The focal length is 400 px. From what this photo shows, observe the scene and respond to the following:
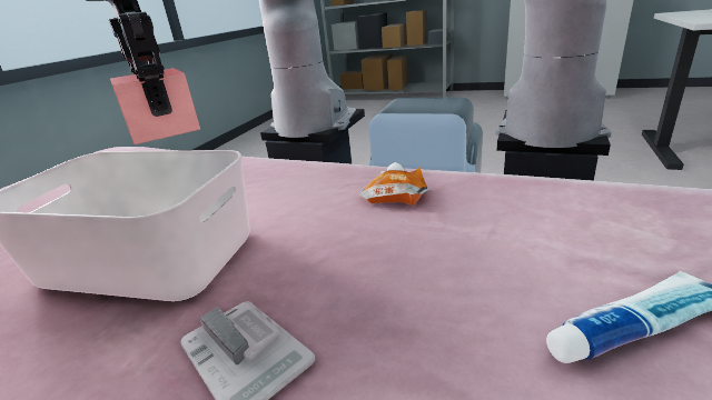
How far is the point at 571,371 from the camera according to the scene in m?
0.293

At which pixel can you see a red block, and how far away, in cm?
[137,106], 43.1 cm

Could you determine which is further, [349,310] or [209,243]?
[209,243]

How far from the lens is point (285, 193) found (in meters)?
0.619

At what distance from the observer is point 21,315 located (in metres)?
0.414

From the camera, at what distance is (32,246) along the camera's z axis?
1.306ft

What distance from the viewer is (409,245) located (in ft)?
1.511

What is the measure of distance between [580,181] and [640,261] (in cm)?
19.0

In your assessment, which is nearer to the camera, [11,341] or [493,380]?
[493,380]

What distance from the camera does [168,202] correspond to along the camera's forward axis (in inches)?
21.14

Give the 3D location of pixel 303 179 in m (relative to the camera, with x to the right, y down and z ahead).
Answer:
(-0.089, -0.035, 0.664)

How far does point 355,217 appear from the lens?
531 mm

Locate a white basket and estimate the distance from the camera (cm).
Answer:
[134, 220], 34.3 cm

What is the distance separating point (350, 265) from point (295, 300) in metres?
0.076

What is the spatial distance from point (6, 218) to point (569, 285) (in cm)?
54.4

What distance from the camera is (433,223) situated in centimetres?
49.7

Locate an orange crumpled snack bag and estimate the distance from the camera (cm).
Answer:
(378, 189), 55.3 cm

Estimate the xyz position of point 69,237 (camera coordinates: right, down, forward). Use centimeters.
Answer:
(-27.3, 3.5, 37.6)

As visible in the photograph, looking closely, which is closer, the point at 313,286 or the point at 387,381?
the point at 387,381

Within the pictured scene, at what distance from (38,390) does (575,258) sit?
19.89 inches
